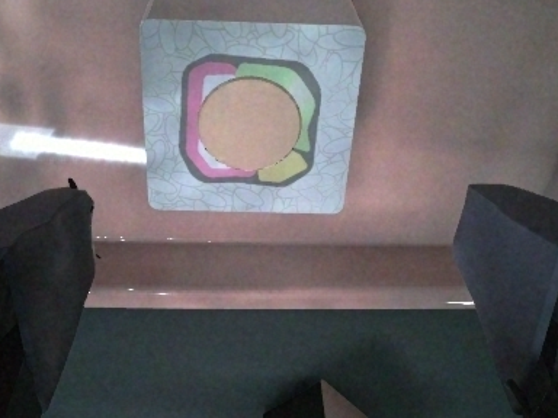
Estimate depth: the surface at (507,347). ~8.8 centimeters.
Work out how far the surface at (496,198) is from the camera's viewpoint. ~9.1 centimeters.
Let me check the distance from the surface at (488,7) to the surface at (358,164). ~4.1 centimeters.
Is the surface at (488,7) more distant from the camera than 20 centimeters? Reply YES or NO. NO.
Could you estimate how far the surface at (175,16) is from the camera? ~11.1 centimeters.
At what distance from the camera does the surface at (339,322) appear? ~18.0 centimeters.
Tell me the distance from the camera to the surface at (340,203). ~13.1 centimeters.
